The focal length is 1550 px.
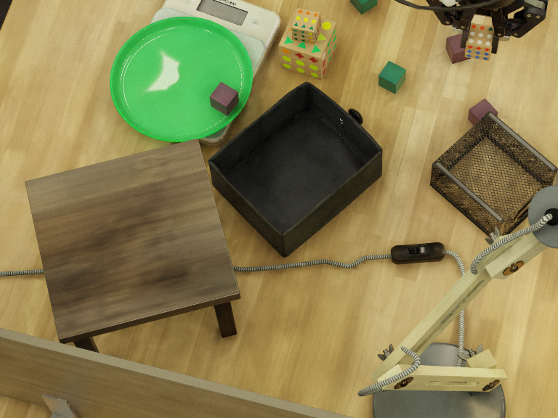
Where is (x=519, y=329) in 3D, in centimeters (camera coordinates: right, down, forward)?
(27.8, 14.0, 179.2)

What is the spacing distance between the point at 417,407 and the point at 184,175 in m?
0.37

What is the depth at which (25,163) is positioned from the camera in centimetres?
191.2

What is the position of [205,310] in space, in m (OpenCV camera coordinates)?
(-0.086, 0.120, 1.820)

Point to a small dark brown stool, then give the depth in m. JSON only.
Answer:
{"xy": [115, 242], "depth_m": 1.701}

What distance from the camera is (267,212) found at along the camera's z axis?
6.089 feet

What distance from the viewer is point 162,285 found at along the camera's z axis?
1677 mm

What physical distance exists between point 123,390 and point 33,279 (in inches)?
12.41

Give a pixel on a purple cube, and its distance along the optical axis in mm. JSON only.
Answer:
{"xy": [221, 103], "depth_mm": 1870}

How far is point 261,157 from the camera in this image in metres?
1.89

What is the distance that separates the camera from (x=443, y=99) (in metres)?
1.92

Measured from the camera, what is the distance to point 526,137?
1.90 metres

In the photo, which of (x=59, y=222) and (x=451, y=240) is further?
(x=451, y=240)

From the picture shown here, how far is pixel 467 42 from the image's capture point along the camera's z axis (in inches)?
70.76

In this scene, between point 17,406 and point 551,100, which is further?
point 551,100

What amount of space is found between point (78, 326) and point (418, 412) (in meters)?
0.40

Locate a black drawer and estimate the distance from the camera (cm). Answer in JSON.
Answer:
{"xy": [290, 179], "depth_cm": 187.2}

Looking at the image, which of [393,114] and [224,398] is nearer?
[224,398]

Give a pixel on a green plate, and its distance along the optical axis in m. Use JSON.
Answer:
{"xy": [158, 59], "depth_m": 1.928}

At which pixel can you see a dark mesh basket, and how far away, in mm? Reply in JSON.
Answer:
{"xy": [535, 154], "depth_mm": 1817}

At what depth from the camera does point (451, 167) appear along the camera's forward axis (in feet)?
5.96

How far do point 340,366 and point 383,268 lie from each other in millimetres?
133
